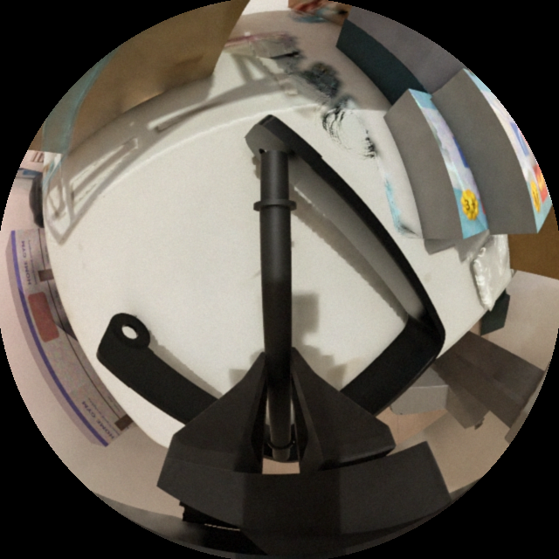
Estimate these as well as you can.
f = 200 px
What's the spatial distance between the clear plastic bag at (490, 281) and the point at (139, 389)?
approximately 38.4 cm
What is the distance between the camera and the point at (334, 202)?
approximately 9.9 cm
What depth does the camera see the clear plastic bag at (490, 281) at?
approximately 14.5 cm
So is the point at (276, 438) further from the camera than 7 cm, would you say? Reply YES or NO.
YES
From this vantage point, how far off is the point at (300, 422)?
approximately 7.7 cm
How far apart, point to point, are the point at (276, 438) and the toy box at (493, 220)?
approximately 25.2 cm
